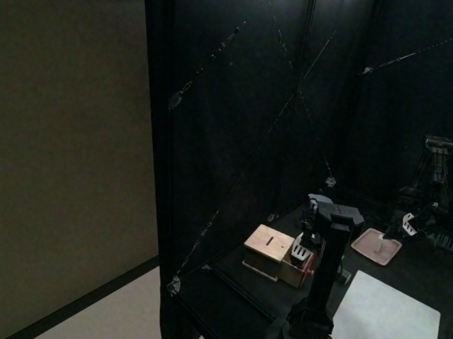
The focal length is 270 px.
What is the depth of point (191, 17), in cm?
63.1
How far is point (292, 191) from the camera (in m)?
1.396
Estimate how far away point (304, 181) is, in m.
1.462
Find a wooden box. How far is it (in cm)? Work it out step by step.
Location: (262, 244)
Edges: (268, 278), (290, 236)
Apparent size = √((290 - 268)² + (278 - 236)²) = 47 px
Real size ≈ 18.1 cm
Distance = focal length · real size / apparent size = 270 · 18.1 / 47 = 104.0 cm
